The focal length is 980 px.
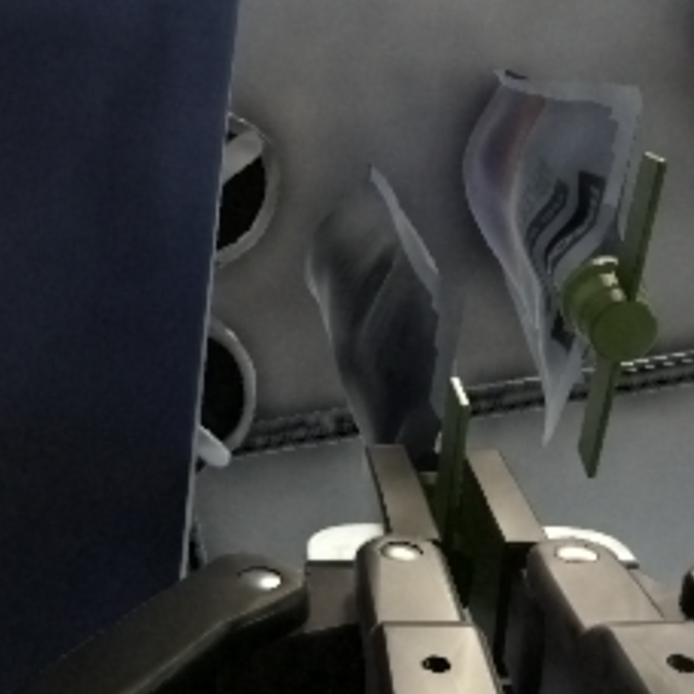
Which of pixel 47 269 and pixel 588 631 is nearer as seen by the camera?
pixel 588 631

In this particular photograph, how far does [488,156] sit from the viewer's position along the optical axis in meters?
0.271

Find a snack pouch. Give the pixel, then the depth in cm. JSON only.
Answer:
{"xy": [573, 168], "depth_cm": 22.2}

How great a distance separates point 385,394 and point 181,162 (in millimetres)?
65

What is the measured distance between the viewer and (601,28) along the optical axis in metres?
0.288

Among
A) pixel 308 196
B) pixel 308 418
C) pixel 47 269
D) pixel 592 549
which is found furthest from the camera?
pixel 308 418

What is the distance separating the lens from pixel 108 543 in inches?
7.43

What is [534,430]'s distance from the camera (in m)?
0.344

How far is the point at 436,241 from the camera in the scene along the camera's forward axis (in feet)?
1.022

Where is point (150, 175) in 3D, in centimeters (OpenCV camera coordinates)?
(-3.0, -2.6, 15.0)

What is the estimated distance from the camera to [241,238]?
0.301m

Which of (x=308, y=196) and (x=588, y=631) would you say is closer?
(x=588, y=631)

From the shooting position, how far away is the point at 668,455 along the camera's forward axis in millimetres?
353

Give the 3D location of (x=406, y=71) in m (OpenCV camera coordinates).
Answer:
(0.017, -0.080, 0.289)

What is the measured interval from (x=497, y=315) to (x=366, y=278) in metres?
0.120

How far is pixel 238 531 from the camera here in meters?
0.353

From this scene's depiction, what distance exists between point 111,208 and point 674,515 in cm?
27.6

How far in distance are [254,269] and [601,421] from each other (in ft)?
0.474
